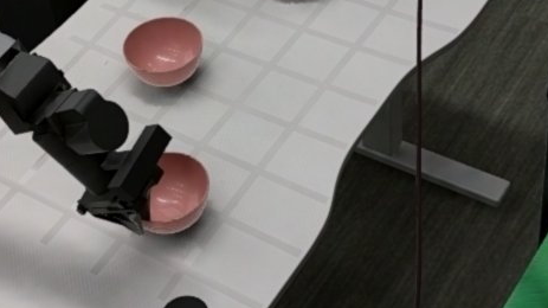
**How far is the pink bowl at x=147, y=44 from me, looking through this camera?**
Approx. 1.74 meters

**Give the depth of the point at x=295, y=106 relative to the camera.**
Approx. 1.67 meters

**How far is the point at x=180, y=103 from me, looking through this camera?**
Approx. 1.69 meters

**Is it the case that the point at x=452, y=11 is closer to the camera than the point at x=526, y=71? Return a boolean.**
True

